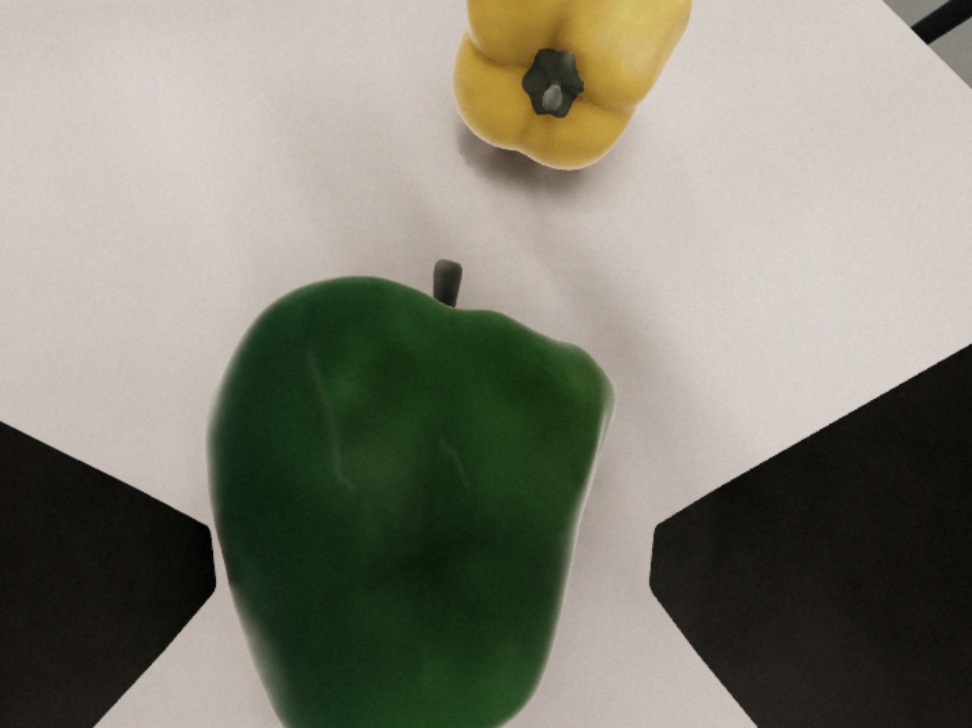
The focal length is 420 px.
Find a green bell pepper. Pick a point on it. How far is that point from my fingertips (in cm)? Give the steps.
Where the fingertips would meet: at (433, 556), depth ≈ 7.1 cm
Green bell pepper: at (391, 548), depth ≈ 6.4 cm
Ahead = object depth − fingertip depth = 6.4 − 7.1 = -0.7 cm
Right of the fingertips ≈ -0.6 cm
Down from the fingertips ≈ -0.3 cm
Distance = √(ahead² + right² + down²) = √((-0.7)² + (-0.6)² + (-0.3)²) = 1.0 cm
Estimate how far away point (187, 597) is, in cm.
6.3
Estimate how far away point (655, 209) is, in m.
0.173
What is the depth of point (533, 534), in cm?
6.8
